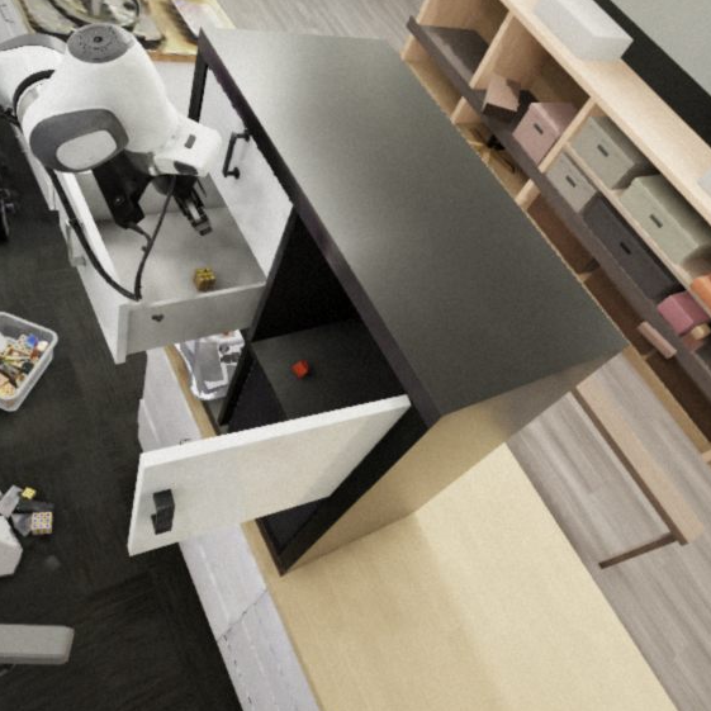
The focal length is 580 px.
The segment joining the white drawer at [260, 189] and the spot at [205, 5] has a length of 2.006 metres.
In camera coordinates, the spot at [325, 639] has a depth of 1.219 metres.
Comparing how far the large white cabinet door at [302, 459] and the white drawer at [260, 189] are from the camera, the farther is the white drawer.
In this photo, of the spot at [205, 5] and the spot at [501, 502], the more distant one is the spot at [205, 5].
The spot at [508, 489] sits 1.624 metres from the camera.
Taking depth into account, the large white cabinet door at [302, 459] and the spot at [508, 489] are 1.043 metres apart.
